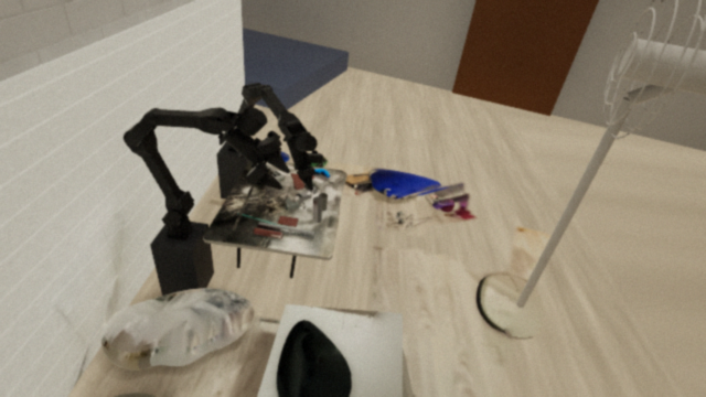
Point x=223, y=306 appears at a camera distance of 4.3 ft.
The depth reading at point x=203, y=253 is 4.7 ft.
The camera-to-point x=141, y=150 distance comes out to 3.8 ft.
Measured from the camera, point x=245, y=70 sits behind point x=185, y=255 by 5.5 ft.
